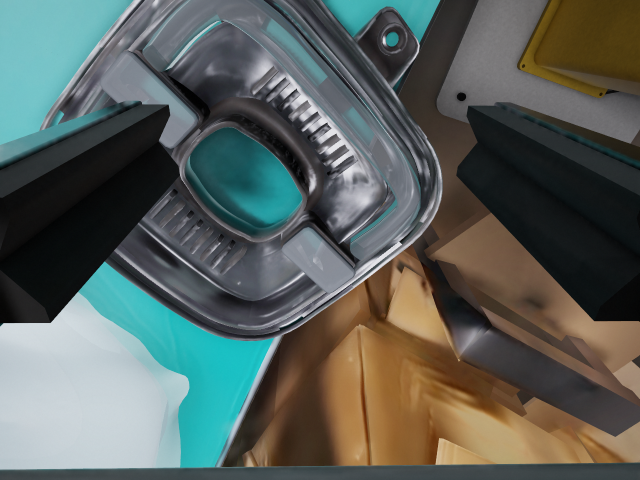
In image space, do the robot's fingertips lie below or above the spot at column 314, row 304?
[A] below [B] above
[B] above
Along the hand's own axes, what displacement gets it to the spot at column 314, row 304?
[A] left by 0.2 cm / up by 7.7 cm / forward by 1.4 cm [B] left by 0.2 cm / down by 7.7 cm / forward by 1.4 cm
[B] left by 0.2 cm / down by 7.7 cm / forward by 1.4 cm
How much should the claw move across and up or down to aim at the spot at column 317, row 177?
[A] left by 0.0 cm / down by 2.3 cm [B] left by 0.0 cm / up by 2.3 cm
[A] left by 0.0 cm / down by 2.3 cm
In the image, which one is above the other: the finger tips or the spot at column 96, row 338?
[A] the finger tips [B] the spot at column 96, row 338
[A] the finger tips
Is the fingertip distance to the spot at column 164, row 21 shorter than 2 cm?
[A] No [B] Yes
[A] No
